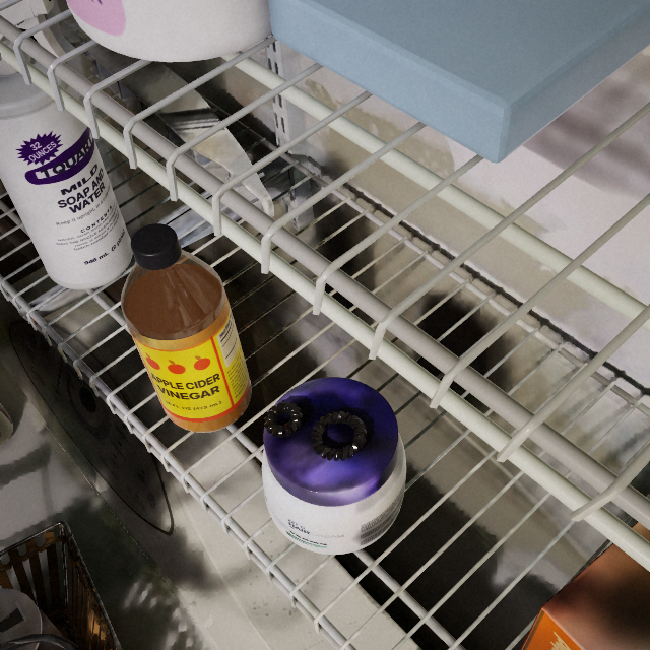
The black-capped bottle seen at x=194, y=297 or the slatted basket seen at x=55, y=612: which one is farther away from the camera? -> slatted basket
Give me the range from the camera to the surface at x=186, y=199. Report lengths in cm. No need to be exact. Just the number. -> 31
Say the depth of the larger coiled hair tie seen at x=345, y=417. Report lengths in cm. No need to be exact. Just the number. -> 55
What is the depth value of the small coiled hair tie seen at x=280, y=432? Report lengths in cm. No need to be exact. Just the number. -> 55
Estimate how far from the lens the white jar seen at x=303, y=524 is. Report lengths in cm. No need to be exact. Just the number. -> 56
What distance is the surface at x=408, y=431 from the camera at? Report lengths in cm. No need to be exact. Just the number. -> 112
